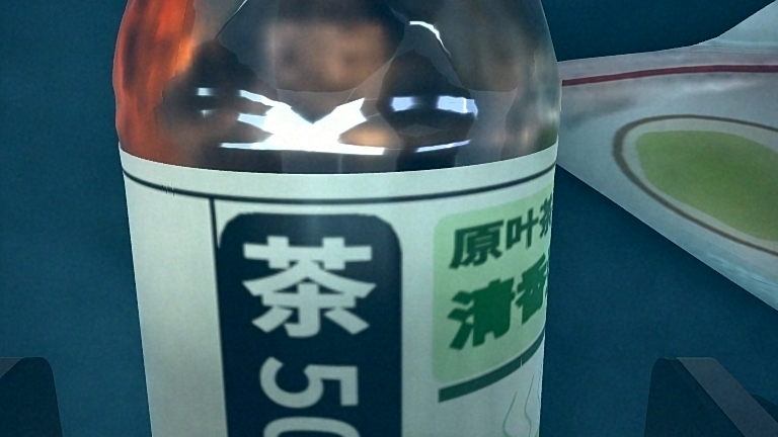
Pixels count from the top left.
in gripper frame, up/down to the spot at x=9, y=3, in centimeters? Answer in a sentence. Go 5.8cm up.
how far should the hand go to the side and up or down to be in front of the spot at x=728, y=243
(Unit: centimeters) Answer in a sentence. Jog 6.8cm to the right and 1.6cm up.
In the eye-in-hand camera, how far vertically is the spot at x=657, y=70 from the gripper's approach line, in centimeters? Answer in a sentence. It's 4.7cm up.
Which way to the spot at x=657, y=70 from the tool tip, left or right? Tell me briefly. Right, that's it.
